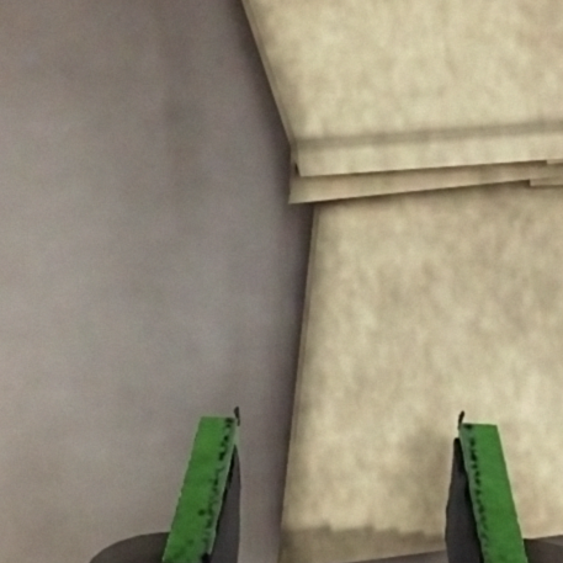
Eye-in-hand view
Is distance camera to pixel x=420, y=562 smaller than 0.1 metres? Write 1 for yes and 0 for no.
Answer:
0
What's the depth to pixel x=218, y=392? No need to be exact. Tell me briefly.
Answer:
I'd estimate 0.21 metres.
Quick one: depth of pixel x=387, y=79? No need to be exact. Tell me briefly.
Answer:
That's 0.18 metres.
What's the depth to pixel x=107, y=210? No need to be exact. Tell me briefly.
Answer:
Depth: 0.21 metres.
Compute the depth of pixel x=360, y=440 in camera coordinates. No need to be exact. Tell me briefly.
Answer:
Maybe 0.19 metres.
